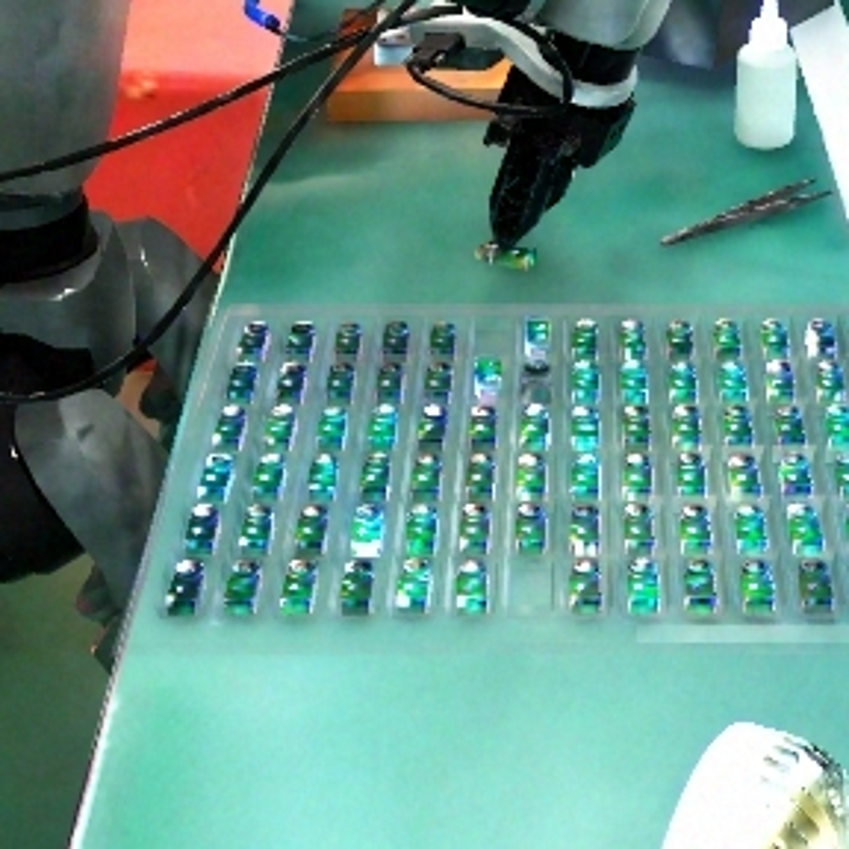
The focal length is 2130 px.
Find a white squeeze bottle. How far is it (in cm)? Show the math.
Location: (756, 104)
Opposite edges: (763, 149), (768, 50)
Size in pixels = sqrt((768 - 763)^2 + (149 - 50)^2) = 99 px
Physical size: about 6.1 cm
Depth = focal length * physical size / size in pixels = 2130 * 6.1 / 99 = 131.2 cm
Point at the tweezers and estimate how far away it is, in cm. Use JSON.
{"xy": [750, 207], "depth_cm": 121.1}
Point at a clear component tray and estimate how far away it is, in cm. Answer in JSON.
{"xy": [369, 546], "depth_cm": 91.6}
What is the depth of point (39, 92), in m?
1.143
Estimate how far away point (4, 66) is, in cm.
113.2
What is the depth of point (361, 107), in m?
1.336
